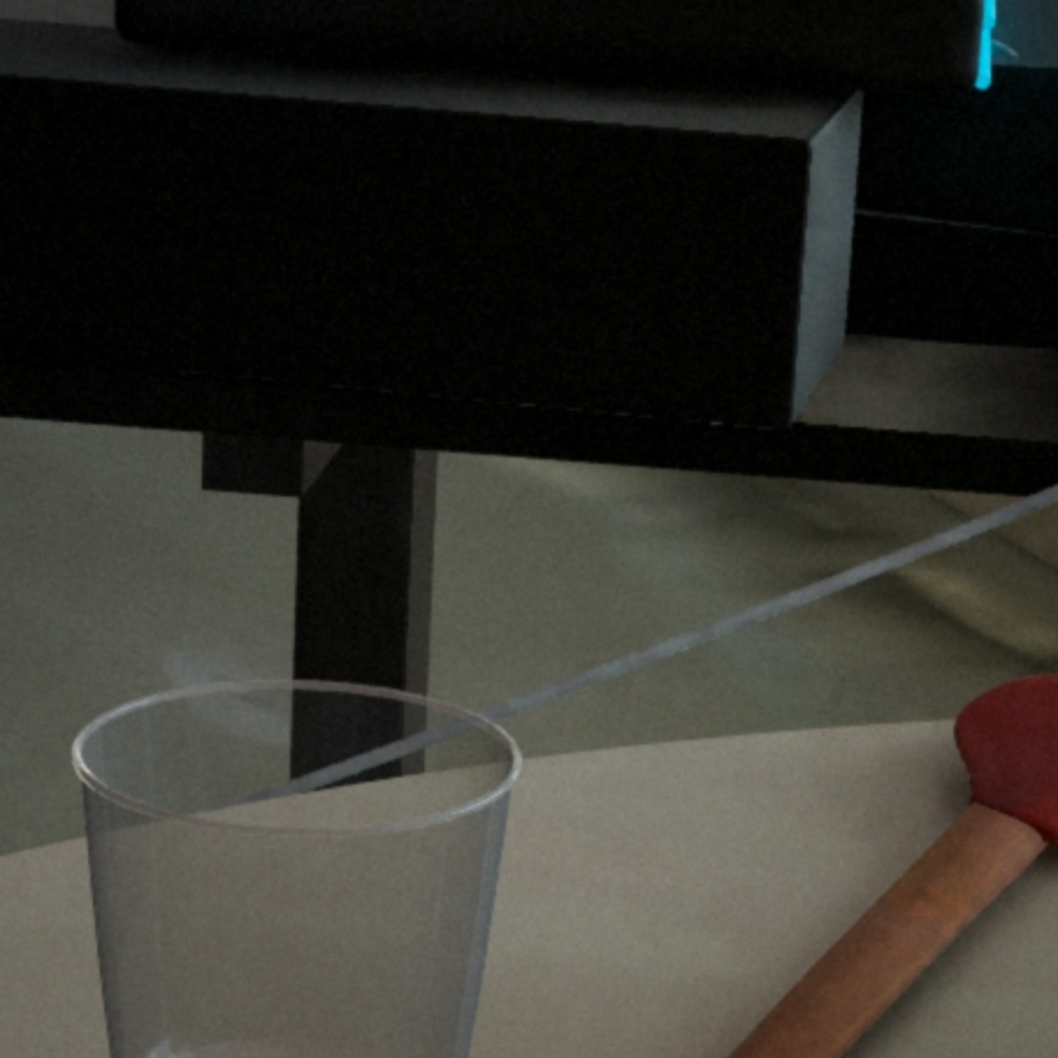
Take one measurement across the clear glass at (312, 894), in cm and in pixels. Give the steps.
Real size: about 6.8 cm
Edges: (93, 894), (496, 894)
Apparent size = 496 - 93 = 403 px
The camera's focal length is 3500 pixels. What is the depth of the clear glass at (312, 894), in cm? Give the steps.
Distance = focal length * real size / apparent size = 3500 * 6.8 / 403 = 59.1 cm
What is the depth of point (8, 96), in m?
1.157
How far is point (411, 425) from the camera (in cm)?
116.2
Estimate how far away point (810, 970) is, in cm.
67.5
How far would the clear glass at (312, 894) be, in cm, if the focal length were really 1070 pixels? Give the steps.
Distance = focal length * real size / apparent size = 1070 * 6.8 / 403 = 18.1 cm
